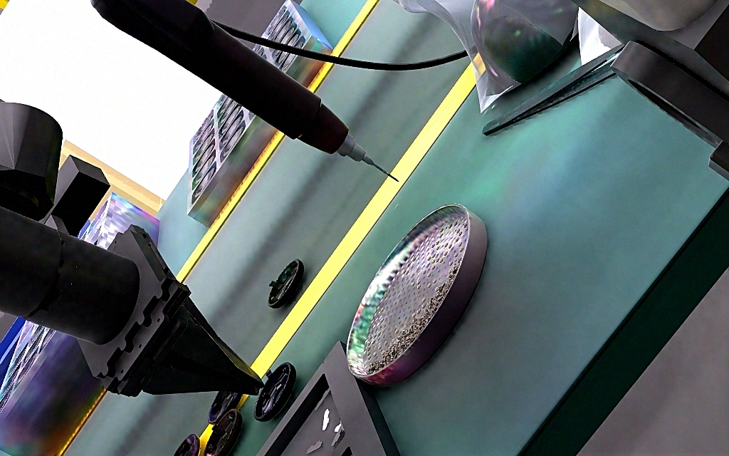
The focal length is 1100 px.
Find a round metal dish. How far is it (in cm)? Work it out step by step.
Position in the image: (434, 273)
Endpoints: (362, 380), (473, 213)
Span in the image = sqrt((473 - 362)**2 + (380 - 213)**2) = 201 px
Real span ~ 10.9 cm
Depth = focal length * real span / span in the image = 1100 * 10.9 / 201 = 59.7 cm
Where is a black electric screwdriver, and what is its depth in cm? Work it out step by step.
Position in the image: (228, 68)
Endpoints: (237, 102), (265, 59)
Span in the image = sqrt((265 - 237)**2 + (102 - 59)**2) = 51 px
Real span ~ 3.0 cm
Depth = focal length * real span / span in the image = 1100 * 3.0 / 51 = 64.7 cm
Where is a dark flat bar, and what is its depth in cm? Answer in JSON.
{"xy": [574, 78], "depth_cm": 59.8}
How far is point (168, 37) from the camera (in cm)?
60.7
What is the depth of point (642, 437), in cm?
164.2
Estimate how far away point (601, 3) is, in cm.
23.0
